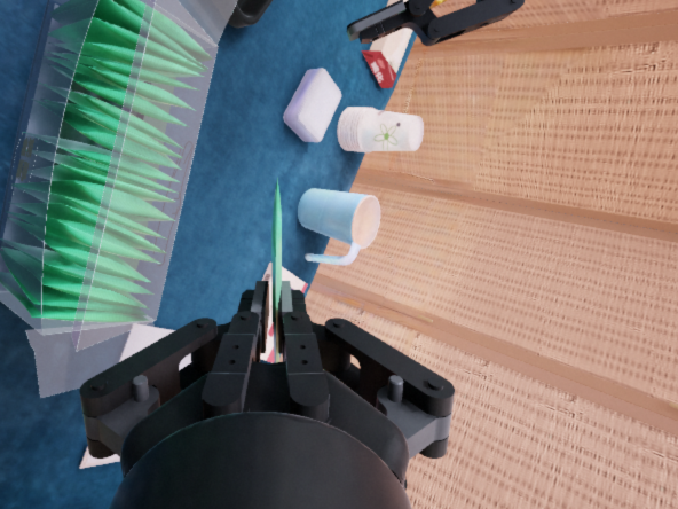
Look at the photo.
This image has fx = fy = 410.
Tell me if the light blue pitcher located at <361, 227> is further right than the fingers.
Yep.
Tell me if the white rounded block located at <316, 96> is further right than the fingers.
Yep.
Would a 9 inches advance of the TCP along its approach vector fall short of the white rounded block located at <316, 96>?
Yep.
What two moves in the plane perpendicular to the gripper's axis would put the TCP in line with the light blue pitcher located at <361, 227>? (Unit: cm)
12.5 centimeters right, 7.9 centimeters down.
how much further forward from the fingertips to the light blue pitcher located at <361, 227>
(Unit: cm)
39.3 centimeters.
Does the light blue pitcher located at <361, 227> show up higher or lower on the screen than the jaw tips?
Higher.
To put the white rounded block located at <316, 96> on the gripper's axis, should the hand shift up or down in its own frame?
Up.
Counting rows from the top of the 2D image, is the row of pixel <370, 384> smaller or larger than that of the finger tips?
Larger.
